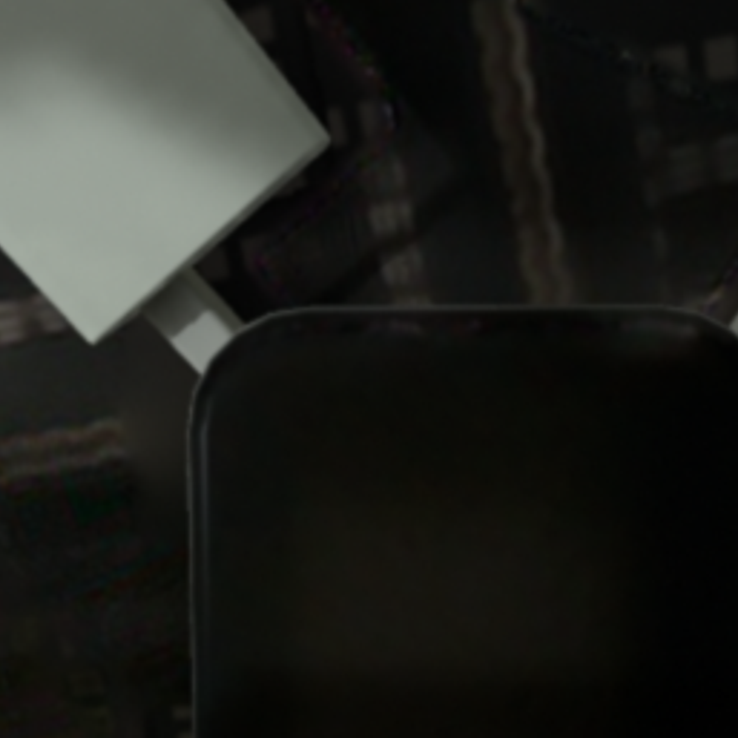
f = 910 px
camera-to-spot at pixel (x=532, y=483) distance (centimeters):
8.4
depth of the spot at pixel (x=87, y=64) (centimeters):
12.8
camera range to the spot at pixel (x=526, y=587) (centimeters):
8.4
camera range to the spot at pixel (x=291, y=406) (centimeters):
8.5
